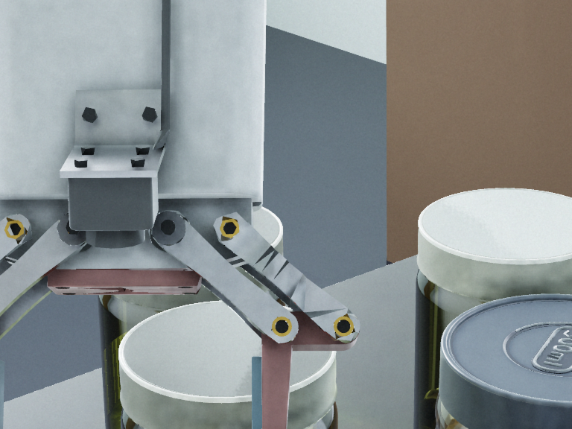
1. Which is farther out, pixel (106,268) or pixel (449,355)?
pixel (449,355)
2. Which is farther out, pixel (156,304) or pixel (561,412)?
pixel (156,304)
3. Say the depth of pixel (45,249). Use centimetres.
52.7
4. Can you tell if pixel (135,193) is more than 30 centimeters away from the camera? True or false?
True.
5. How far away from the viewer does pixel (269,372) sit in centimetres?
52.5
